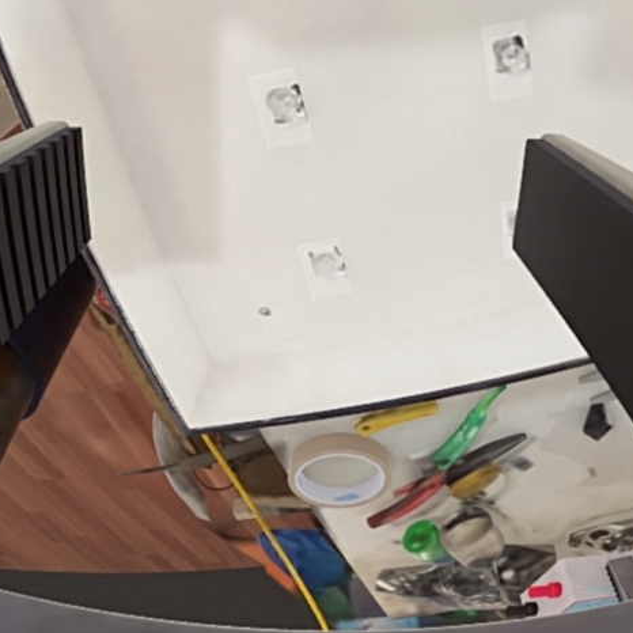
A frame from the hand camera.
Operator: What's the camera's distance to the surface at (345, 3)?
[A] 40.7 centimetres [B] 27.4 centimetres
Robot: [B] 27.4 centimetres
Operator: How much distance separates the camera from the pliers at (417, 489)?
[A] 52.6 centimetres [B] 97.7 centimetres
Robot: [A] 52.6 centimetres
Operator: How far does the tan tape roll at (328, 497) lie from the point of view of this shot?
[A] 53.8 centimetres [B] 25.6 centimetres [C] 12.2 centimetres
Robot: [A] 53.8 centimetres
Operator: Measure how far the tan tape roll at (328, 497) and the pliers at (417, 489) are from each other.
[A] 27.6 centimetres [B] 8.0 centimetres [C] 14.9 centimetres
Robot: [B] 8.0 centimetres
